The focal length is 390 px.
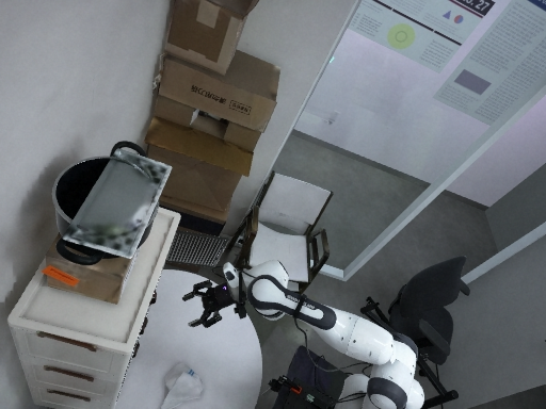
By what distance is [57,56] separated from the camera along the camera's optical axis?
31.42 inches

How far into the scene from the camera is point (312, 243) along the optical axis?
272.1 centimetres

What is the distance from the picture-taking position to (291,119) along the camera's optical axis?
2.23m

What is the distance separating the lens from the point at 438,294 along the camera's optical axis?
2384mm

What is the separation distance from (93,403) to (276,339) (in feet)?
5.29

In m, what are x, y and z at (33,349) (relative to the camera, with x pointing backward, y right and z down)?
(-1.036, -0.644, 0.391)

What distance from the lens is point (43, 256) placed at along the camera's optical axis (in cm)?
113.7

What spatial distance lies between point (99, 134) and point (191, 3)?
2.166 feet

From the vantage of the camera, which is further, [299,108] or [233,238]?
[233,238]

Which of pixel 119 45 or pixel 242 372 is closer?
pixel 119 45

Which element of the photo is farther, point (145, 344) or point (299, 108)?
point (299, 108)

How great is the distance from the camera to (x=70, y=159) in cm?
108.2

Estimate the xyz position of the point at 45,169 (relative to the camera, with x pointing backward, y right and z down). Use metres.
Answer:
(-0.938, -0.554, -0.084)

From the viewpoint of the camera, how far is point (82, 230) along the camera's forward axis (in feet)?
2.71

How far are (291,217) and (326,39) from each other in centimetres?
133.4

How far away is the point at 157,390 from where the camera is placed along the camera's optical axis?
1671 millimetres

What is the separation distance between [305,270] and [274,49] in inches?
54.43
